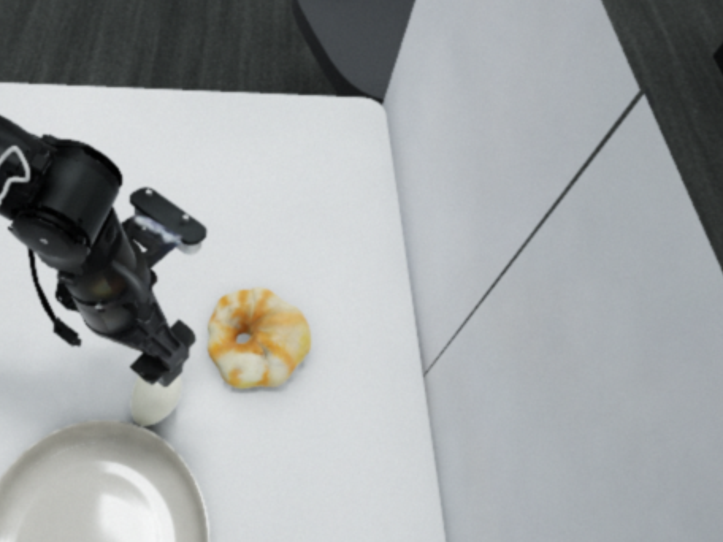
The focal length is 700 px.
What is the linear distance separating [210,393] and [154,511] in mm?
122

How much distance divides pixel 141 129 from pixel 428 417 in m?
0.490

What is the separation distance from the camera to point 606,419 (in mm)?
451

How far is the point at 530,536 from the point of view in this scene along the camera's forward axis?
1.805ft

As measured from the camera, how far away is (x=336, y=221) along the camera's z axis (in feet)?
2.841

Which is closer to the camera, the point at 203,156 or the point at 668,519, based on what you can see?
the point at 668,519

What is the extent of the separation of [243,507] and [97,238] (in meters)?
0.347

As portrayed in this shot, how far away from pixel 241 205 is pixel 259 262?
3.20 inches

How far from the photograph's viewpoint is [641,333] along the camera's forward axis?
0.416 m

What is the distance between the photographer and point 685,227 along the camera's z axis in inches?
14.85

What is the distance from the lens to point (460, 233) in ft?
2.245

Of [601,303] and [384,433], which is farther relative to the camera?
[384,433]

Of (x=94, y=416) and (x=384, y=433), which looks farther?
(x=384, y=433)

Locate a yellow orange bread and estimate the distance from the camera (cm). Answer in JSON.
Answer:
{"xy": [268, 357], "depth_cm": 72.8}

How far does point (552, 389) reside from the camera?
0.514 m

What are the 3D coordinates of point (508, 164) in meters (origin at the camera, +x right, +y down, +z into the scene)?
(0.109, -0.087, 0.576)

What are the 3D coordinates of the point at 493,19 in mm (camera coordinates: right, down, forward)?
(109, -215, 601)

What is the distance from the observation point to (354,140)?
0.931 m
